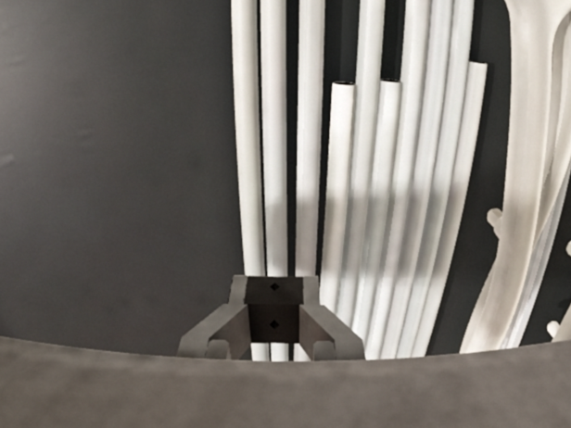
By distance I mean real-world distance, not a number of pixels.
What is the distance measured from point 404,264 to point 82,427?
0.545 feet

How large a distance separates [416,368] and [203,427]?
0.165ft

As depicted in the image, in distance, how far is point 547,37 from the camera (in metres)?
0.116

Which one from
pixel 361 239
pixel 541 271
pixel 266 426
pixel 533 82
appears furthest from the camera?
pixel 541 271

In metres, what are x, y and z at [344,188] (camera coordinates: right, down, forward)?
(0.026, -0.011, 0.182)

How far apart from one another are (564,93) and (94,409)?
0.194 metres

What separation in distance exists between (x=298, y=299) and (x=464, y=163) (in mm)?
105

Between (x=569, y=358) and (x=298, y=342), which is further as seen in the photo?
(x=298, y=342)

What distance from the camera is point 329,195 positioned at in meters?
0.184

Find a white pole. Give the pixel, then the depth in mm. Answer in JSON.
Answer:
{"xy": [248, 21], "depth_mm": 147}

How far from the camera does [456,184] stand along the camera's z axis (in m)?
0.185

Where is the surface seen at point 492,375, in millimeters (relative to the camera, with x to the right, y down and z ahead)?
(49, 39, 87)

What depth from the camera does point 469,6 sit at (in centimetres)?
14.6

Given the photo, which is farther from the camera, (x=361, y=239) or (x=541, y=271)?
(x=541, y=271)

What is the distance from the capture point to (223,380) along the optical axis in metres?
0.090

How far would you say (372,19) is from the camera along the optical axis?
0.148 metres

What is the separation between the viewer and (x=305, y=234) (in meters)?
0.191

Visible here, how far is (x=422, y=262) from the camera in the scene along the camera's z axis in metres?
0.205
